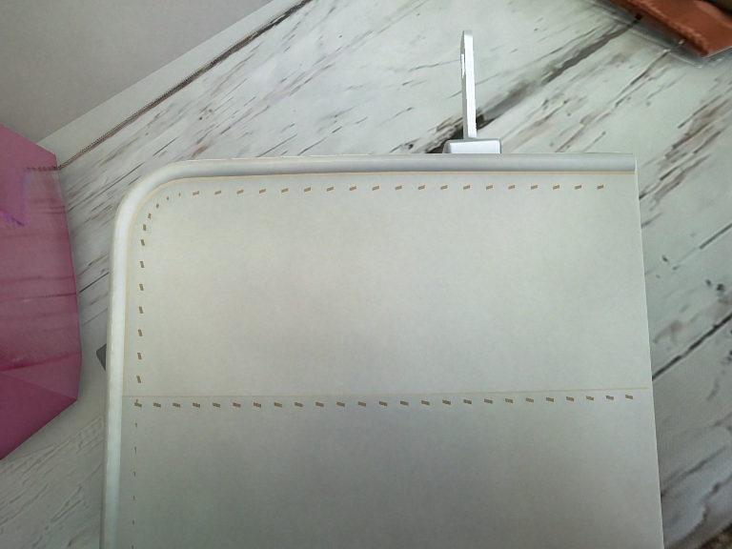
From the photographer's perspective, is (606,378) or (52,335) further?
(52,335)

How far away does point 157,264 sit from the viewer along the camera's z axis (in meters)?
0.08

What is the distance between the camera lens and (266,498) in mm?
76

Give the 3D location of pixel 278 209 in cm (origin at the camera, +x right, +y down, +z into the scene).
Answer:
(-1.4, -1.0, 8.1)

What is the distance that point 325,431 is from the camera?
77 mm

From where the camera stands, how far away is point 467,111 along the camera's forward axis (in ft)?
0.30

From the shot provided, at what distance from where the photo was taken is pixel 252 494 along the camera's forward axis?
0.08 meters

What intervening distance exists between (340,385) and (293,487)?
17 millimetres

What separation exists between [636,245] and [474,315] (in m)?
0.03

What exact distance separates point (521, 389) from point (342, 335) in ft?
0.10

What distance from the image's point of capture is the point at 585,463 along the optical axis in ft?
0.26

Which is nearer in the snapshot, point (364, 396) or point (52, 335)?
point (364, 396)

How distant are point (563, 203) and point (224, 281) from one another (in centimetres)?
5.6

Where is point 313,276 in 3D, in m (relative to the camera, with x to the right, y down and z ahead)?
(-0.008, 0.000, 0.079)

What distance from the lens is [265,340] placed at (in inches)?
3.10

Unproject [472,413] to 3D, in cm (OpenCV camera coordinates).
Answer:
(1.6, 2.1, 7.7)

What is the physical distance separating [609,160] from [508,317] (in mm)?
31

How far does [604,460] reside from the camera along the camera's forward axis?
7.8 centimetres

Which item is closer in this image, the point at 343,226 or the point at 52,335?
the point at 343,226

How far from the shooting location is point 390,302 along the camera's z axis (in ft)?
0.26

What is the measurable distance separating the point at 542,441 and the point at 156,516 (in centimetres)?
6.0
